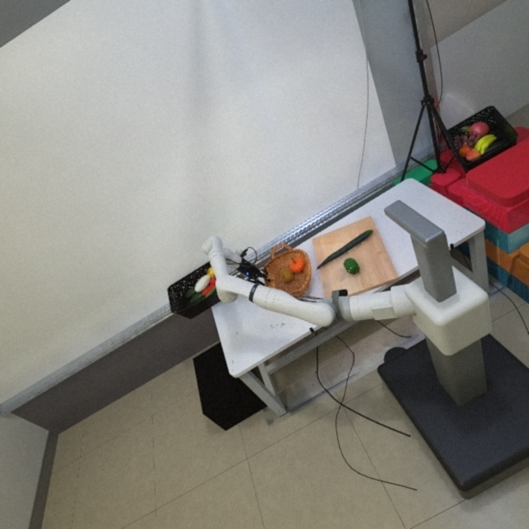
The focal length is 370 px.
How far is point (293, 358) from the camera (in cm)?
226.8
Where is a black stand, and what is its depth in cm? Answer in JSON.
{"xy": [420, 57], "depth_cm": 172.8}
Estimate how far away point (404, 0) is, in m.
1.803
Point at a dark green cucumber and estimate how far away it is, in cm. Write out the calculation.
Position in the image: (331, 257)
Edges: (316, 268), (372, 230)
Size in pixels = sqrt((372 - 316)^2 + (268 - 230)^2) = 68 px
True size: about 35.6 cm
Distance from the camera = focal length * true size / size in pixels = 370 * 35.6 / 68 = 193.7 cm
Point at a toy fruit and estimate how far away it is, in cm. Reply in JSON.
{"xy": [484, 144], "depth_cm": 198.2}
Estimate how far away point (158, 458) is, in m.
2.294
